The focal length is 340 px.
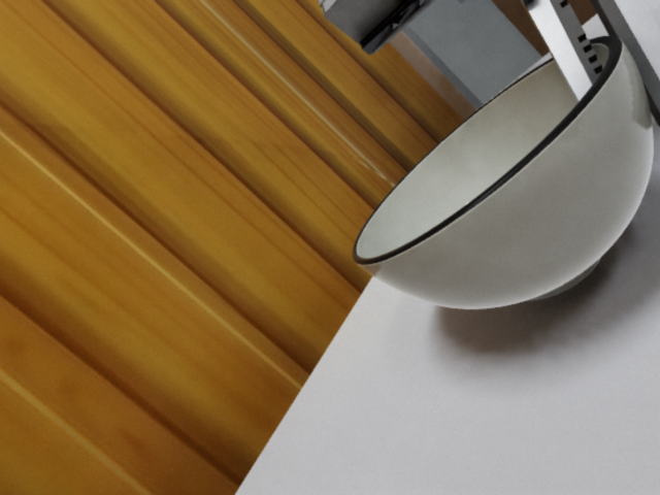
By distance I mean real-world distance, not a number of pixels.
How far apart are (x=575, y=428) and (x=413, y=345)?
9.9 cm

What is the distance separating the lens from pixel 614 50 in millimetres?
94

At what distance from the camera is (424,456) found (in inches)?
5.28

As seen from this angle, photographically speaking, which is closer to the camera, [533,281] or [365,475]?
[533,281]

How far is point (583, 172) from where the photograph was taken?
87 mm

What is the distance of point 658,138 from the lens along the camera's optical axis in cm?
16.5

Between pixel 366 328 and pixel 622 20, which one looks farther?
pixel 366 328

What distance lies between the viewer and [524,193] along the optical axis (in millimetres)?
87

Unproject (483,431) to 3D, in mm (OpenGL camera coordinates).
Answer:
(54, -65, -123)

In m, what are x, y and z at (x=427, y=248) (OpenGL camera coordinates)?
(0.029, 0.000, -0.100)

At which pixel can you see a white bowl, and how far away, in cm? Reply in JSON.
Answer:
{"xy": [506, 226], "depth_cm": 9.1}

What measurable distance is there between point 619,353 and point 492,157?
107mm

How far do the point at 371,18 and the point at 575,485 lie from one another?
7.80 inches

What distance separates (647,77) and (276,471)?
251mm

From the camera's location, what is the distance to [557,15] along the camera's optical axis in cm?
11.2

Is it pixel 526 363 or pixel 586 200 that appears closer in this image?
pixel 586 200

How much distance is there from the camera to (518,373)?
0.129 metres

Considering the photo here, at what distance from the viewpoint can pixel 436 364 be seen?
0.169 m
